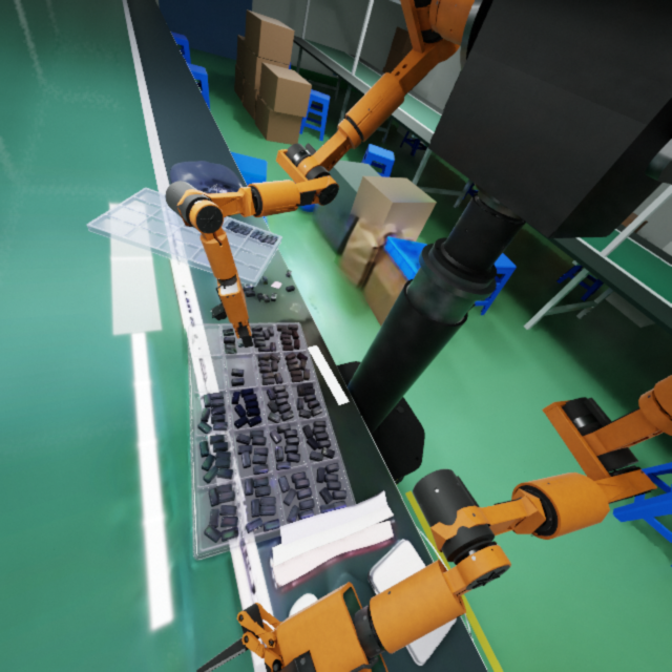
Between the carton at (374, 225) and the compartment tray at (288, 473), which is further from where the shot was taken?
carton

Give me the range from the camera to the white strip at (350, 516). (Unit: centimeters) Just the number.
60.1

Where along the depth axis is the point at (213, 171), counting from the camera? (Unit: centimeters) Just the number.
130.7

